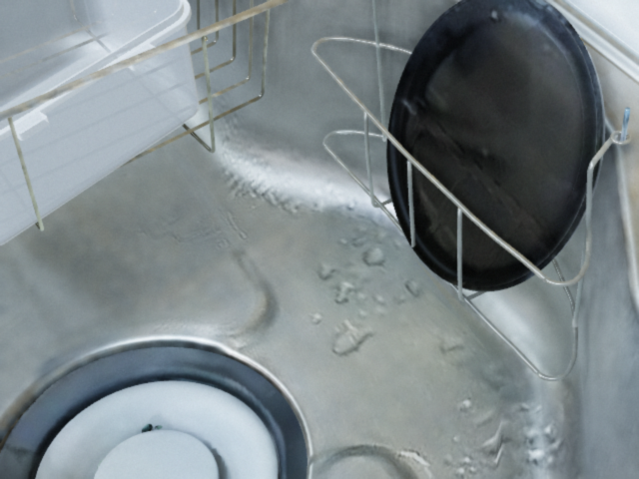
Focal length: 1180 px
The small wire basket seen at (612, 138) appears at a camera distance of 56.4 cm.
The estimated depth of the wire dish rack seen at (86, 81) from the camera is 62.3 cm.
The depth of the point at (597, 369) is 58.5 cm.
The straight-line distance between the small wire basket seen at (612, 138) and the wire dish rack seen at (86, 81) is 27.2 cm.
